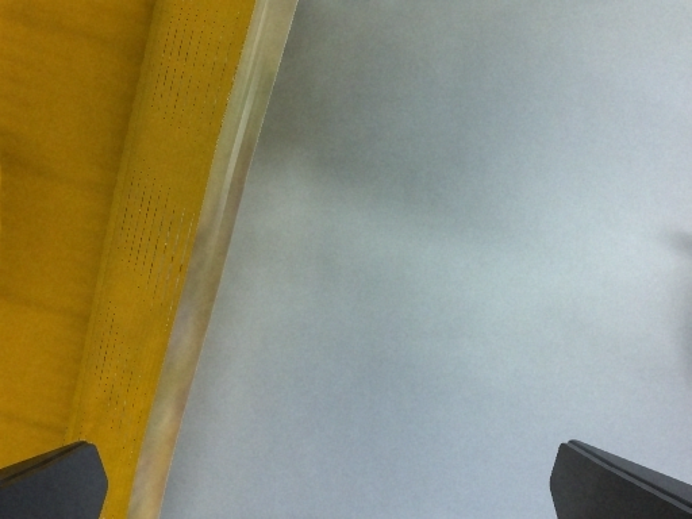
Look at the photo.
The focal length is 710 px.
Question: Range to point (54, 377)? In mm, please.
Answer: About 241 mm from the camera.

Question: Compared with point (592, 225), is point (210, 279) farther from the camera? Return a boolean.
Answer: false

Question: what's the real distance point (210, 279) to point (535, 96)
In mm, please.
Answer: My estimate is 121 mm.

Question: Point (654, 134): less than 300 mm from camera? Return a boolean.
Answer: true

